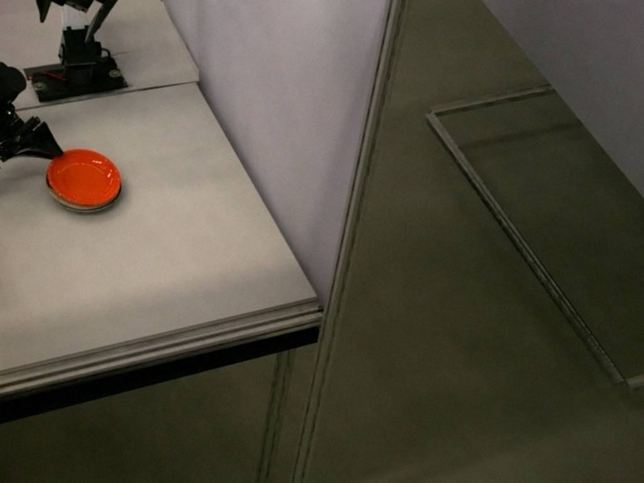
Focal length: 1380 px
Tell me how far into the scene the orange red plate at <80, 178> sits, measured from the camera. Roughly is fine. ~2.9 metres.
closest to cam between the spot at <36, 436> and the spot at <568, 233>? The spot at <36, 436>.
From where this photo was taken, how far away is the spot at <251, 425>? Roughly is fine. ~3.5 metres.
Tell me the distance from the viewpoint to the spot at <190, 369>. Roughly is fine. ~2.7 metres.
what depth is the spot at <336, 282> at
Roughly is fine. ~2.6 metres.
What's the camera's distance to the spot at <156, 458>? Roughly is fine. ~3.4 metres.
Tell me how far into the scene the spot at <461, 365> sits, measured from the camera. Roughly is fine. ~3.7 metres.
